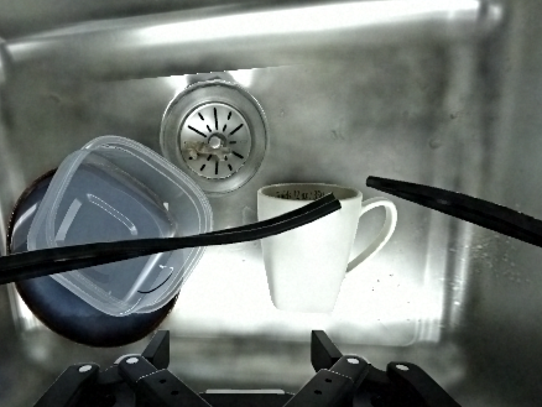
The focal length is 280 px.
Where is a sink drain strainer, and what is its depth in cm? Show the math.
Position in the image: (218, 124)
Edge pixels: (189, 115), (241, 166)
Apparent size = √((241 − 189)² + (166 − 115)²) = 73 px
True size ≈ 8.2 cm
Distance = focal length × true size ÷ apparent size = 280 × 8.2 ÷ 73 = 31.5 cm
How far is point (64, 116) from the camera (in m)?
0.324
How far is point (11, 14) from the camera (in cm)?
27.3
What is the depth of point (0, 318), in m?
0.342
